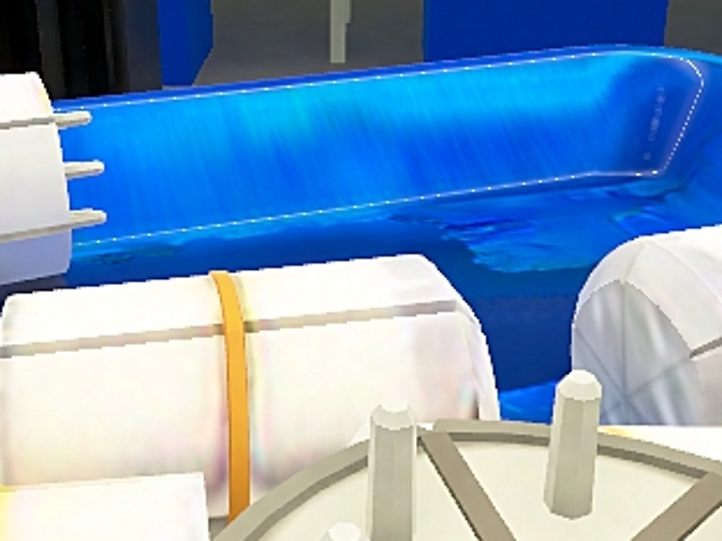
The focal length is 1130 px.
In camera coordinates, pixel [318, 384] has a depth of 12.5cm.
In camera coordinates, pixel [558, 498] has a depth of 7.0cm.
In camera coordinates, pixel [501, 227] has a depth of 25.4cm.
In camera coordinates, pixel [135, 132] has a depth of 24.6cm.
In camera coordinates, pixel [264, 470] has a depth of 12.2cm.
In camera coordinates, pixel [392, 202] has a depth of 26.4cm.
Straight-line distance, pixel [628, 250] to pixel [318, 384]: 5.1cm.
